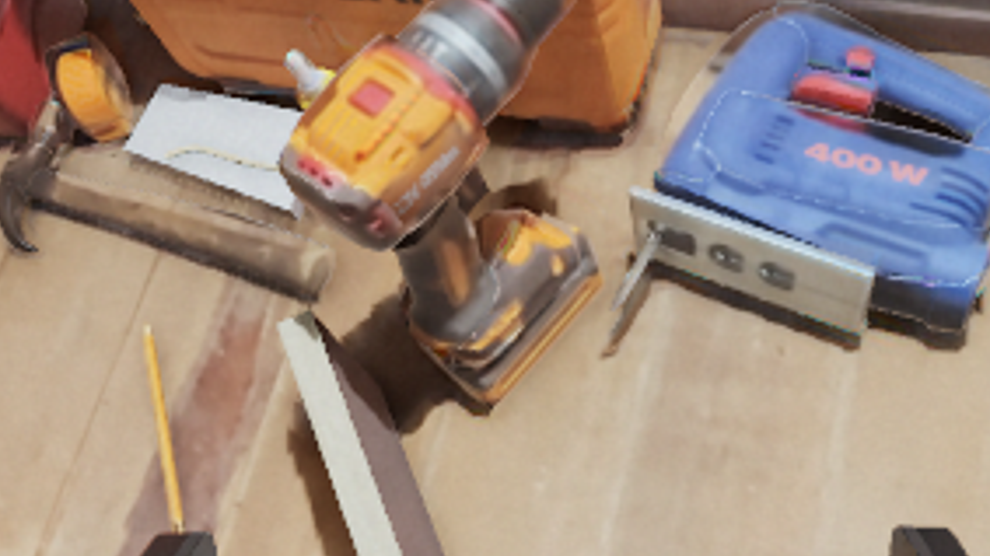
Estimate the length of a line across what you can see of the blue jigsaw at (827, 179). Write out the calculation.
Actual span ≈ 17.5 cm
Endpoints: (786, 307), (875, 31)
Apparent span = √((875 − 786)² + (307 − 31)²) = 290 px
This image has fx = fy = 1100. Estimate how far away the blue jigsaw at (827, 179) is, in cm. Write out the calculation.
Distance from the camera = focal length × actual span / apparent span = 1100 × 17.5 / 290 = 66.4 cm
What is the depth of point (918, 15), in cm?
67.1
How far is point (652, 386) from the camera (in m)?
0.645
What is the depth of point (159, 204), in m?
0.724
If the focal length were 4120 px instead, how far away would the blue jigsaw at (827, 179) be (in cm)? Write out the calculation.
Distance from the camera = focal length × actual span / apparent span = 4120 × 17.5 / 290 = 248.6 cm
